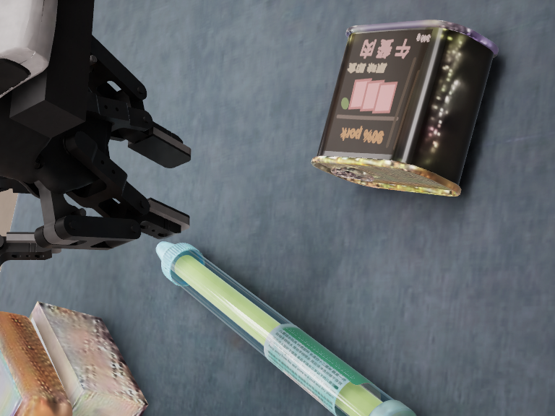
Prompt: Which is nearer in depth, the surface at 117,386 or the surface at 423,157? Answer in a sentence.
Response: Between the surface at 117,386 and the surface at 423,157, the one more in the foreground is the surface at 423,157.

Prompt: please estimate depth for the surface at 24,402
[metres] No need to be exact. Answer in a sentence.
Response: The image puts the surface at 24,402 at a depth of 0.74 m.

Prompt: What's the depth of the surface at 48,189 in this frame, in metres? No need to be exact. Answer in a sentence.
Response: The surface at 48,189 has a depth from the camera of 0.56 m.

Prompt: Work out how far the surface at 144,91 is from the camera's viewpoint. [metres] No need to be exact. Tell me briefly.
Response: The scene depth at the surface at 144,91 is 0.64 m.

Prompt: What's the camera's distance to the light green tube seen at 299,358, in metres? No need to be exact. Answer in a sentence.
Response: The image puts the light green tube seen at 299,358 at a depth of 0.63 m.

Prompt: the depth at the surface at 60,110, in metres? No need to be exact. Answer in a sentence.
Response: Relative to the camera, the surface at 60,110 sits at a depth of 0.48 m.

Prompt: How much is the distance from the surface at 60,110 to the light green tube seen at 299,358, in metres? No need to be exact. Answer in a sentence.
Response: The Euclidean distance from the surface at 60,110 to the light green tube seen at 299,358 measures 0.23 m.

